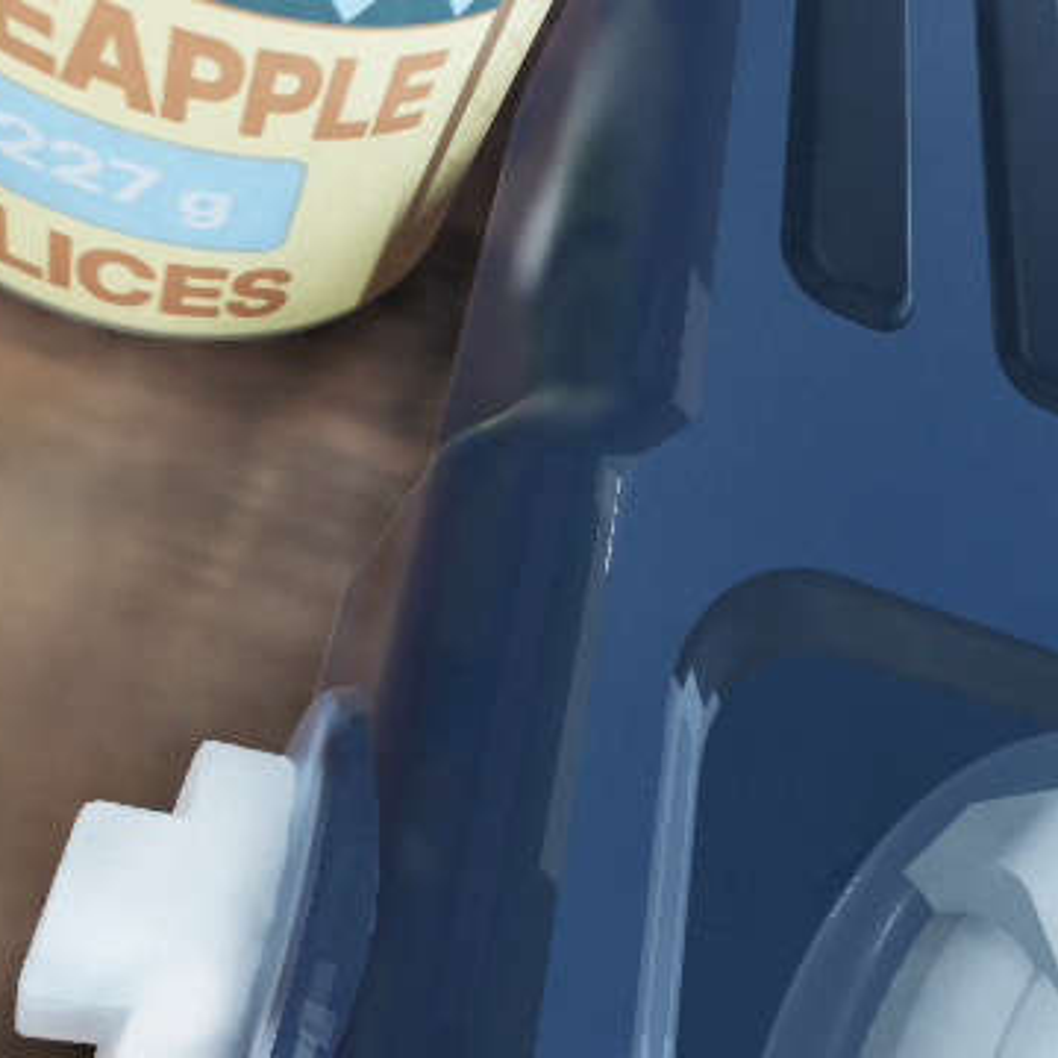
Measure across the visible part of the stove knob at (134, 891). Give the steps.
Physical size ≈ 1.2 cm
Endpoints: (59, 871), (270, 928)
Size in the image = sqrt((270 - 59)^2 + (928 - 871)^2) = 219 px
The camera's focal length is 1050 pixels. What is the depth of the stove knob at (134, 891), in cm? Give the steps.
Depth = focal length * physical size / size in the image = 1050 * 1.2 / 219 = 5.8 cm
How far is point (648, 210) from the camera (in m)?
0.085
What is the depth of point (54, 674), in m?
0.089
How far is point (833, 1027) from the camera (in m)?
0.064
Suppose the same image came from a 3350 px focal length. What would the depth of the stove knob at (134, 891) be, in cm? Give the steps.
Depth = focal length * physical size / size in the image = 3350 * 1.2 / 219 = 18.4 cm
